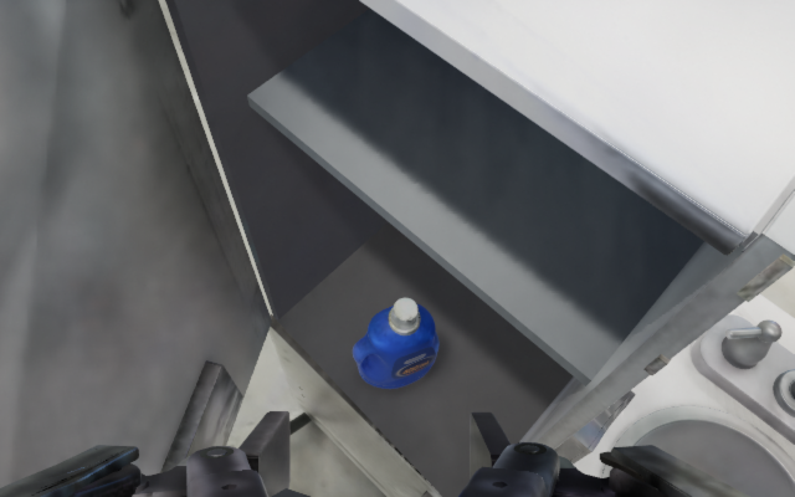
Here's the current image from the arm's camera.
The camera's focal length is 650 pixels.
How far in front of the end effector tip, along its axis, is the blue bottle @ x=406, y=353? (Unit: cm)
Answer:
33.6 centimetres.
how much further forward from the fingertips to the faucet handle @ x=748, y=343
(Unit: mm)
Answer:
309 millimetres.
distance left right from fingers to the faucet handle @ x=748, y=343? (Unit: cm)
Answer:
Right by 27.0 centimetres.
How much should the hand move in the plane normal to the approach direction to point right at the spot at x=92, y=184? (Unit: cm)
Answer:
Left by 12.2 centimetres; up by 8.1 centimetres.
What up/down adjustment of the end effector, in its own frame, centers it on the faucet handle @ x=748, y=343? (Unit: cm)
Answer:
Down by 2.1 centimetres.
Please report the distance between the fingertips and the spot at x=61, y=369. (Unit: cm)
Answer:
17.0 centimetres.
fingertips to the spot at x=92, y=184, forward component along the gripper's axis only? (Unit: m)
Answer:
0.088 metres.
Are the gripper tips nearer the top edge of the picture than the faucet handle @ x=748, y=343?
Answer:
No.
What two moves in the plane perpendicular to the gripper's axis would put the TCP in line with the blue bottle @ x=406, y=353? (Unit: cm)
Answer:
Right by 1.2 centimetres; down by 3.4 centimetres.
